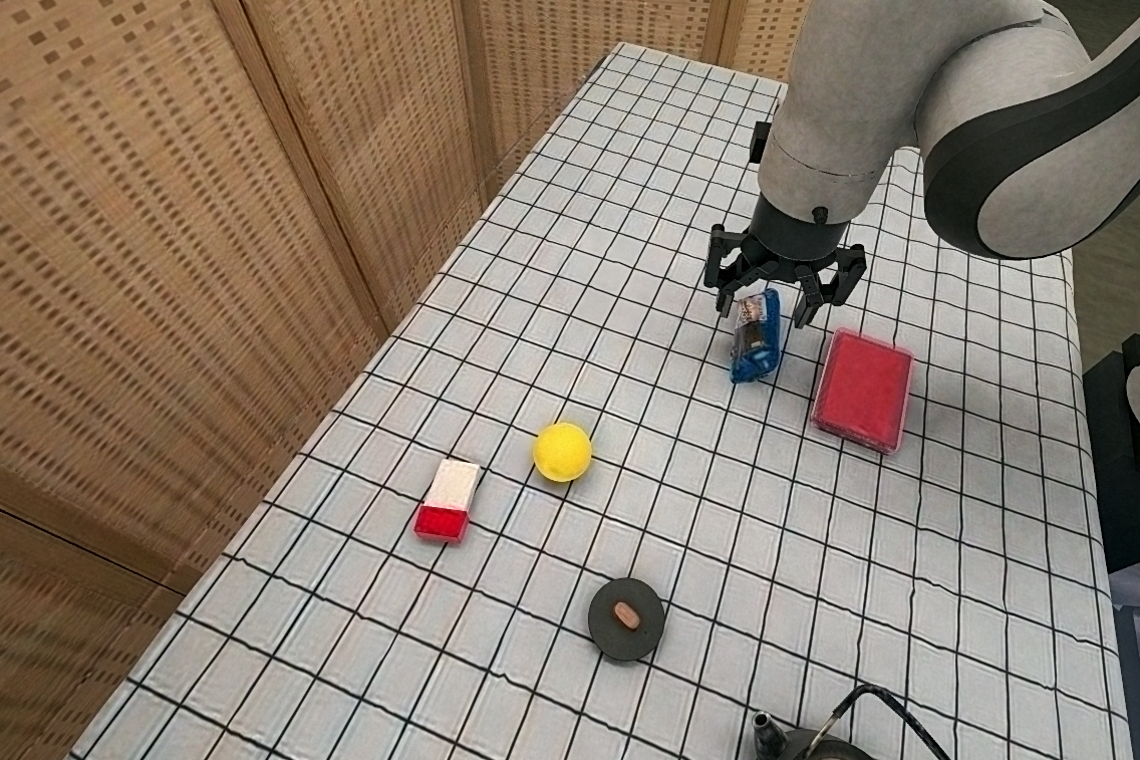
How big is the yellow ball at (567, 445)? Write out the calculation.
Real span: about 4.9 cm
Endpoints: (541, 472), (582, 431)
Span in the image = sqrt((582 - 541)^2 + (472 - 431)^2) = 58 px
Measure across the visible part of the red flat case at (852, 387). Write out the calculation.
Real span: about 8.7 cm
Endpoints: (820, 379), (907, 402)
Span in the image = sqrt((907 - 820)^2 + (402 - 379)^2) = 90 px
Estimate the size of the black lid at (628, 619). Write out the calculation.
Real span: about 6.0 cm
Endpoints: (588, 619), (665, 619)
Span in the image = 665 - 588 = 77 px
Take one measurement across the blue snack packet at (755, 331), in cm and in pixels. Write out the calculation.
Real span: about 9.7 cm
Endpoints: (755, 294), (755, 381)
Span in the image = 381 - 294 = 87 px
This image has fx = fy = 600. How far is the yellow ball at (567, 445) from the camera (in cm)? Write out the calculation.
Distance = focal length * real span / span in the image = 600 * 4.9 / 58 = 50.7 cm
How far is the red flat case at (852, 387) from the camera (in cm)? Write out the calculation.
Distance = focal length * real span / span in the image = 600 * 8.7 / 90 = 58.0 cm
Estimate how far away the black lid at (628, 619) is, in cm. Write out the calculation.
Distance = focal length * real span / span in the image = 600 * 6.0 / 77 = 46.8 cm
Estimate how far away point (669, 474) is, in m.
0.55
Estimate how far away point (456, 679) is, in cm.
44.6
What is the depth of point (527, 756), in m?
0.42
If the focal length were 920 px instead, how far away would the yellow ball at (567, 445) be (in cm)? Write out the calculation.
Distance = focal length * real span / span in the image = 920 * 4.9 / 58 = 77.7 cm
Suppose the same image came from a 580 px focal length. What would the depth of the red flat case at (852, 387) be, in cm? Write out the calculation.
Distance = focal length * real span / span in the image = 580 * 8.7 / 90 = 56.1 cm
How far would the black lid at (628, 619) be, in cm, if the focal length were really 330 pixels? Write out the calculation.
Distance = focal length * real span / span in the image = 330 * 6.0 / 77 = 25.7 cm
